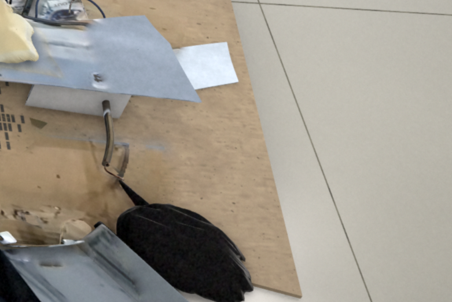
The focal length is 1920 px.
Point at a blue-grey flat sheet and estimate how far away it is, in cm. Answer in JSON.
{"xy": [83, 59], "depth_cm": 219.2}
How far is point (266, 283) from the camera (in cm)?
214.2
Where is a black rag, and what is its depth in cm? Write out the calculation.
Pixel: (177, 253)
Edges: (129, 208), (244, 293)
Size in pixels = √((244 − 129)² + (293 − 208)²) = 143 px
Actual size ≈ 15.9 cm
Distance = focal length × actual size / size in pixels = 1920 × 15.9 / 143 = 213.5 cm
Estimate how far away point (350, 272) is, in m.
2.203
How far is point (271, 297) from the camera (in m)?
2.137
